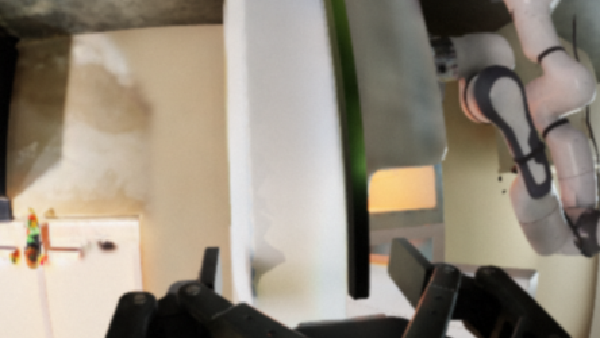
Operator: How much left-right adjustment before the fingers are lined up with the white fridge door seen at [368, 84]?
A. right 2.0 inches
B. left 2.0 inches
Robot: A
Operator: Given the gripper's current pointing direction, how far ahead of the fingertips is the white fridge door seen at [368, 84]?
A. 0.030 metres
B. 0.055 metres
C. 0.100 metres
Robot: B
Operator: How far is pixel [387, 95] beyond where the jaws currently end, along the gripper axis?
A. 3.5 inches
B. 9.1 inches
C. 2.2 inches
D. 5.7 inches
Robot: C
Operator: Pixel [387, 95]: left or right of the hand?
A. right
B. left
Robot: A
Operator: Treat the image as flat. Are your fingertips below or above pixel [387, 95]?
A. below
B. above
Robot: A
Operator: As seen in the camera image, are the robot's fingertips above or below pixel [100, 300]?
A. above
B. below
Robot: A
